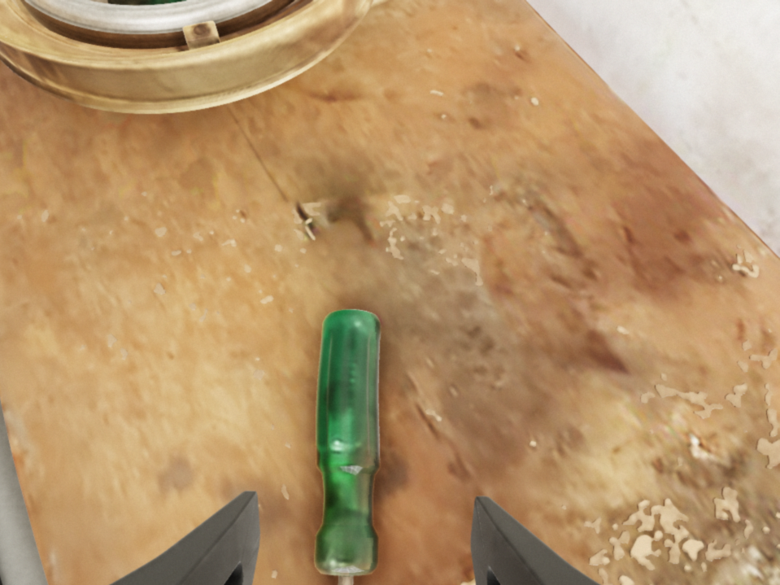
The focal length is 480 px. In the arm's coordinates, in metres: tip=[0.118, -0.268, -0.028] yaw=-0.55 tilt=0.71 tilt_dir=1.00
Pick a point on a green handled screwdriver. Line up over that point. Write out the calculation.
Green handled screwdriver: pixel (351, 523)
Going straight down, the gripper lands at: (361, 511)
Error right in the image ~ -0.003 m
Error up in the image ~ -0.004 m
Image right, in the arm's axes = (cos(yaw), sin(yaw)) = (cos(-0.55), sin(-0.55)) = (0.853, -0.523)
Image up, in the arm's axes = (-sin(yaw), cos(yaw)) = (0.523, 0.853)
Move = error right * image right + error up * image up = -0.003 * (0.853, -0.523) + (-0.004) * (0.523, 0.853) = (-0.005, -0.002) m
Target = tip + move = (0.118, -0.268) + (-0.005, -0.002) = (0.113, -0.270) m
Distance to move = sqrt((-0.005)**2 + (-0.002)**2) = 0.005 m
Lined up to begin with (within 0.02 m)? 0.005 < 0.02, so yes
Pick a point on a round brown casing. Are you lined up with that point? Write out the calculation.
Round brown casing: pixel (26, 42)
Going straight down, the gripper lands at: (361, 511)
Error right in the image ~ -0.153 m
Error up in the image ~ 0.188 m
Image right, in the arm's axes = (cos(yaw), sin(yaw)) = (cos(-0.55), sin(-0.55)) = (0.853, -0.523)
Image up, in the arm's axes = (-sin(yaw), cos(yaw)) = (0.523, 0.853)
Move = error right * image right + error up * image up = -0.153 * (0.853, -0.523) + 0.188 * (0.523, 0.853) = (-0.032, 0.240) m
Target = tip + move = (0.118, -0.268) + (-0.032, 0.240) = (0.086, -0.028) m
Distance to move = sqrt((-0.032)**2 + 0.240**2) = 0.242 m
Lined up (within 0.02 m)? 0.242 >= 0.02, so no
